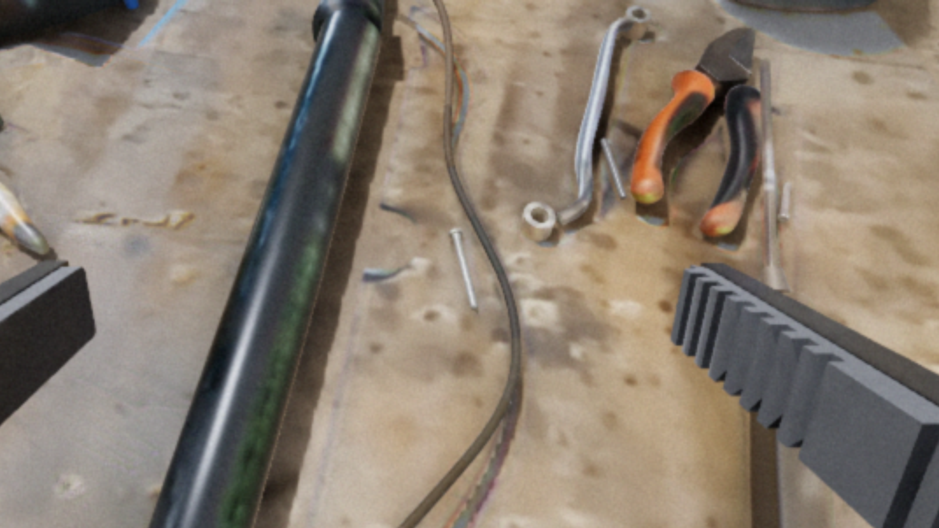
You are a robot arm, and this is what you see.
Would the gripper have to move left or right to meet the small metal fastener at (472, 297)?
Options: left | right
right
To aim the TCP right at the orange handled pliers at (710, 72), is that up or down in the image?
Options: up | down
up
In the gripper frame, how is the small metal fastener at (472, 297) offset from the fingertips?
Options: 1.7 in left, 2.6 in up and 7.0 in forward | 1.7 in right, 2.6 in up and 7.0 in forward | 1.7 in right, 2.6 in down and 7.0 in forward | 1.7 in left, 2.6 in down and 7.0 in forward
1.7 in right, 2.6 in down and 7.0 in forward
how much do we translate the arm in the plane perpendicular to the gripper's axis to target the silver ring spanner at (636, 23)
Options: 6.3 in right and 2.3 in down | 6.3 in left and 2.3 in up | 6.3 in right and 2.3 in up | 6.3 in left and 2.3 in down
6.3 in right and 2.3 in up
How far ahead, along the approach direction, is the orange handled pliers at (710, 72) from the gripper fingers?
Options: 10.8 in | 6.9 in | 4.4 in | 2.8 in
10.8 in
